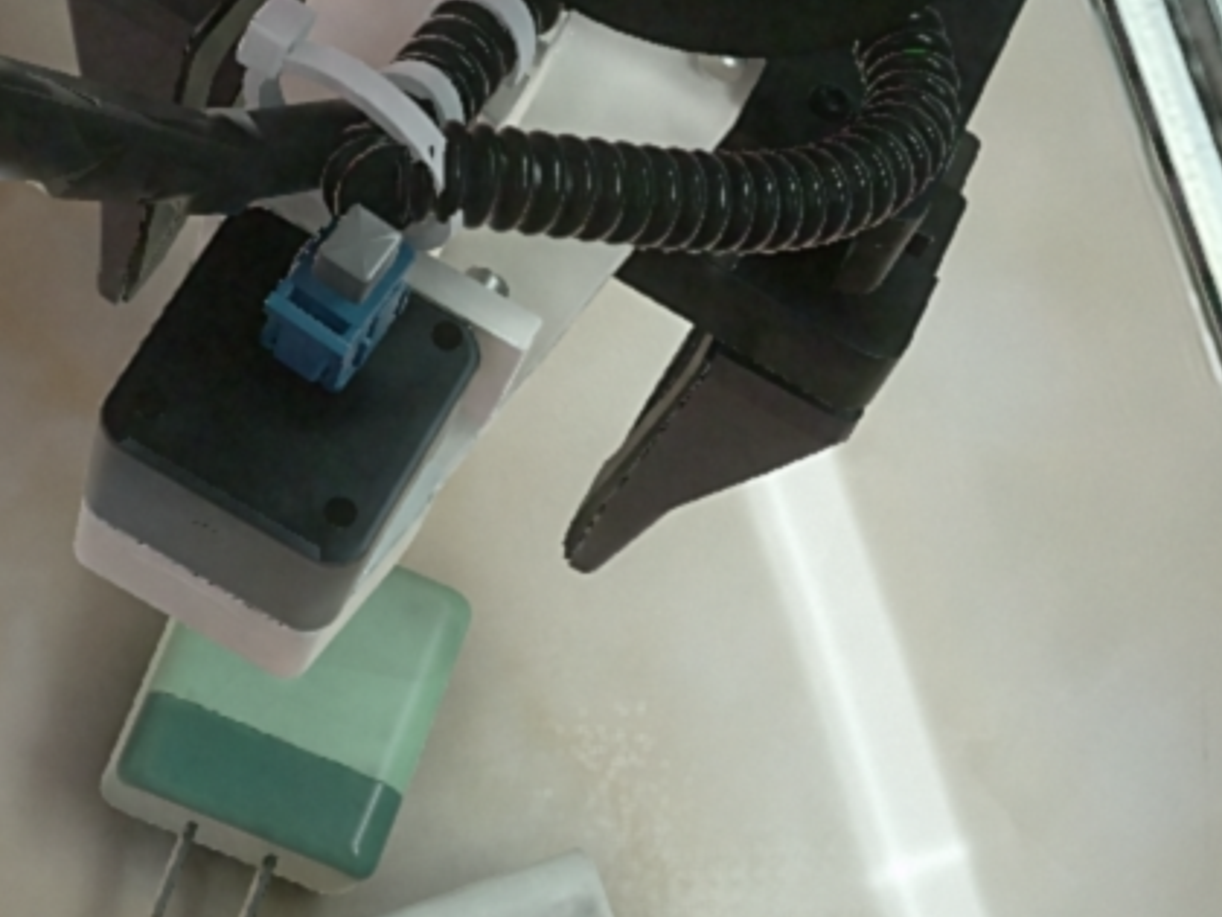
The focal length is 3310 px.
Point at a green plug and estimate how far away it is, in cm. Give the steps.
Location: (309, 740)
Edge pixels: (140, 692), (404, 800)
Size in pixels = sqrt((404 - 140)**2 + (800 - 692)**2) = 285 px
Real size ~ 4.2 cm
Depth = focal length * real size / size in pixels = 3310 * 4.2 / 285 = 48.8 cm
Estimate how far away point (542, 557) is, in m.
0.53
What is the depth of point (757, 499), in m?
0.55
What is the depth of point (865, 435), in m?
0.56
